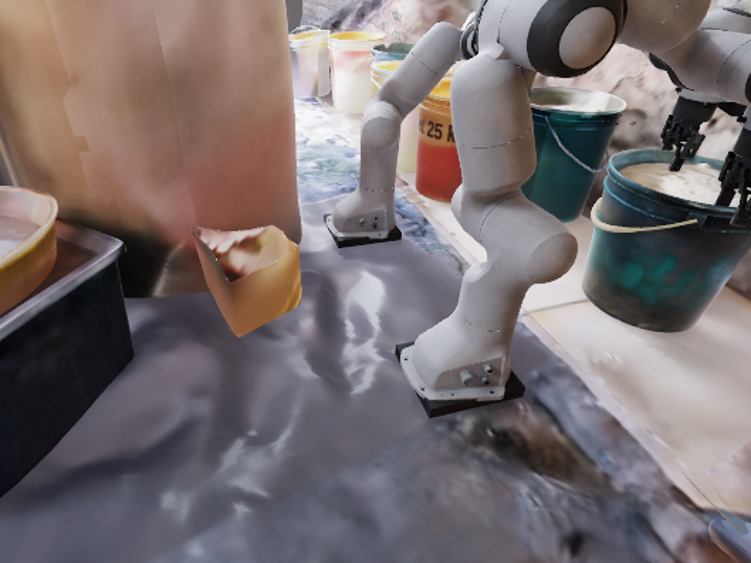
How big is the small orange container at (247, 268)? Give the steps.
Physical span ≈ 23.5 cm
Edge pixels: (207, 284), (299, 256)
Apparent span = √((299 - 207)² + (284 - 256)²) = 96 px
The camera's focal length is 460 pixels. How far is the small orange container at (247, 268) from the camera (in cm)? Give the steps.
Depth = focal length · physical span / apparent span = 460 · 23.5 / 96 = 112.6 cm
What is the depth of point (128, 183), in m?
1.010
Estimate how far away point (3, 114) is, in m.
0.981
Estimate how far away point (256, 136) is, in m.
1.114
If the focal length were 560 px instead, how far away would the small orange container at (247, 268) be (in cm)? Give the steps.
Depth = focal length · physical span / apparent span = 560 · 23.5 / 96 = 137.1 cm
